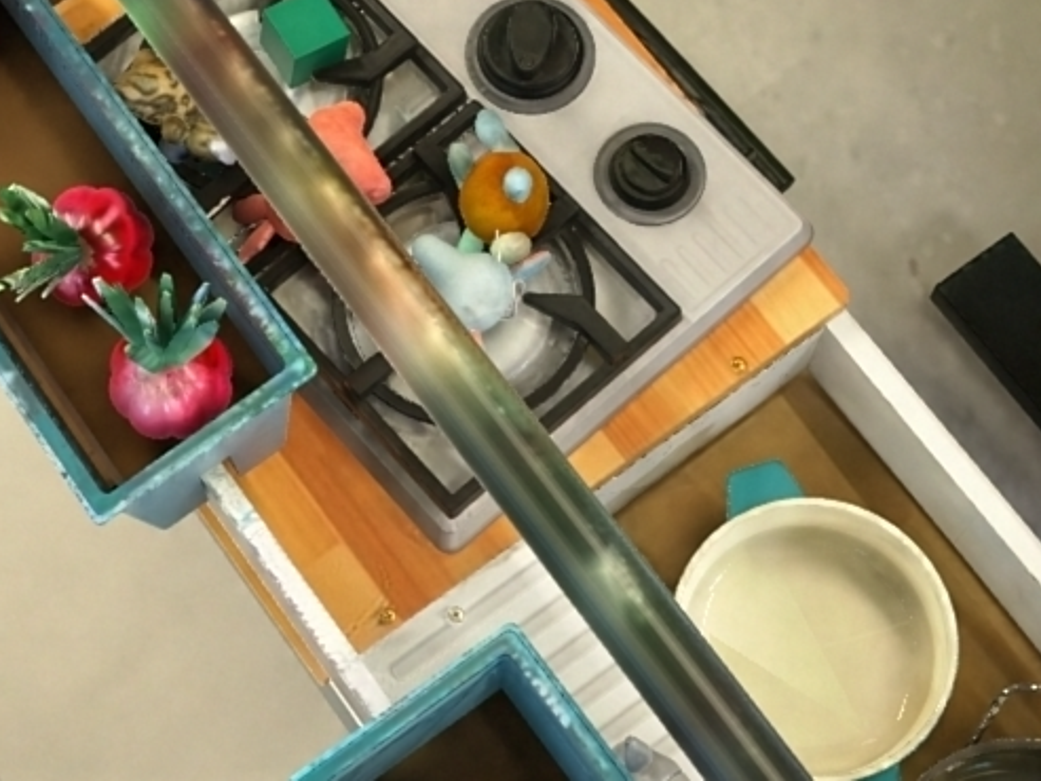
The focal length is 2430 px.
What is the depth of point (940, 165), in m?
1.722
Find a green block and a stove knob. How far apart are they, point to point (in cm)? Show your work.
Green block: pixel (324, 41), depth ≈ 109.4 cm
Stove knob: pixel (518, 39), depth ≈ 110.6 cm
Gap in the image plane ≈ 8.8 cm
Depth gap = 110.6 - 109.4 = 1.2 cm
Distance = √(gap in the image plane² + depth gap²) = √(8.8² + 1.2²) = 8.9 cm
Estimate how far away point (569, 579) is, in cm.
54.9
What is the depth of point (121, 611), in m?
1.640
